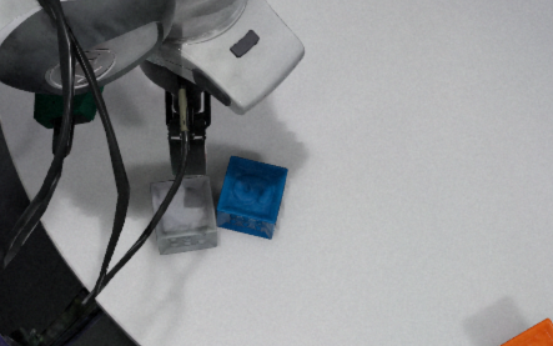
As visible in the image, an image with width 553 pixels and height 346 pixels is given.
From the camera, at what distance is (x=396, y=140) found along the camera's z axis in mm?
952

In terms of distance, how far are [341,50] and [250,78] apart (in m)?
0.377

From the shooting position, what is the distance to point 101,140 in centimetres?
93.4

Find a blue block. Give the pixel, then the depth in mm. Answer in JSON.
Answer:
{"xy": [252, 184], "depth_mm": 873}

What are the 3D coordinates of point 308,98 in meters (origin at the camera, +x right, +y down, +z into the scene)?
(0.032, -0.075, 0.962)

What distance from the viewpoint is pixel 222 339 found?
0.878 metres

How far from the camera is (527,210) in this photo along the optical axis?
936 mm

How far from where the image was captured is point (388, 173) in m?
0.941

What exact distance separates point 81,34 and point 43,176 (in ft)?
1.424

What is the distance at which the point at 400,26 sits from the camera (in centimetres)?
99.5

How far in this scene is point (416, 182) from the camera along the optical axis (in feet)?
3.080

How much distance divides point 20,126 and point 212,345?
0.284 metres

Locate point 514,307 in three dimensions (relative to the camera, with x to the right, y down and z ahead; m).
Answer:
(0.218, 0.123, 0.904)

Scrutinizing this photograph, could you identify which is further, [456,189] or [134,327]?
[456,189]

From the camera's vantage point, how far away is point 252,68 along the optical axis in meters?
0.620

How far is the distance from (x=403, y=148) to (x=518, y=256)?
148 mm
